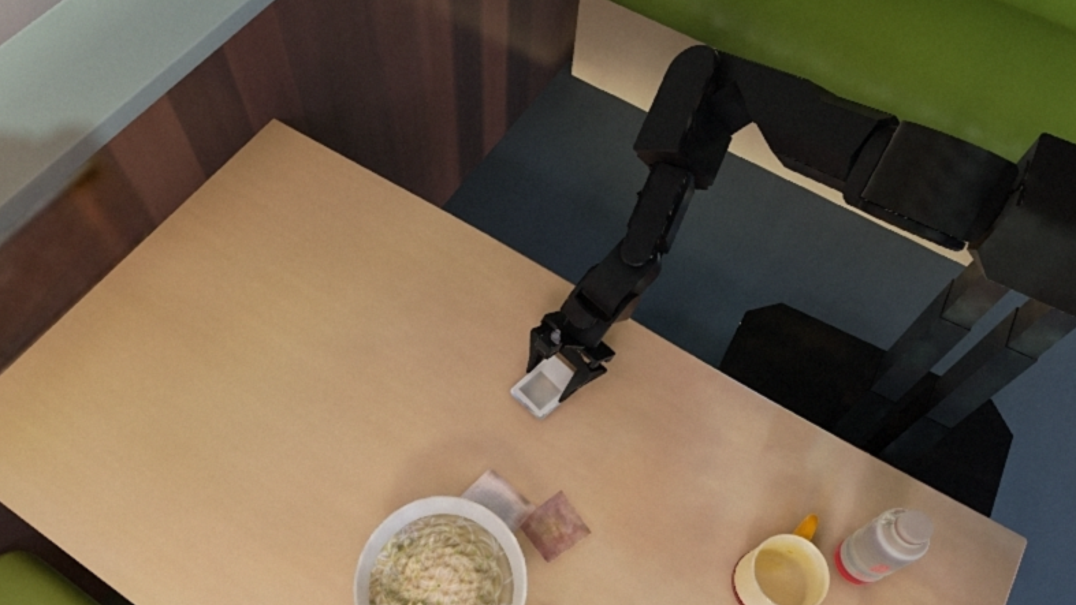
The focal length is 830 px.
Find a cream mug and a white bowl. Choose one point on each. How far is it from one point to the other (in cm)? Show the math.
Cream mug: at (796, 589), depth: about 108.6 cm
White bowl: at (460, 593), depth: about 99.7 cm
Offset in the image plane: about 43.5 cm
Depth offset = 108.6 - 99.7 = 8.9 cm
Straight-line distance = sqrt(offset in the image plane^2 + depth offset^2) = sqrt(43.5^2 + 8.9^2) = 44.4 cm
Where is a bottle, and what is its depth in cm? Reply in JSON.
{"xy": [856, 556], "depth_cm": 104.3}
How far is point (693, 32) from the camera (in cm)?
212.0
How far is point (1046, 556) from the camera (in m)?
1.874
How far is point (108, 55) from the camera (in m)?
1.197
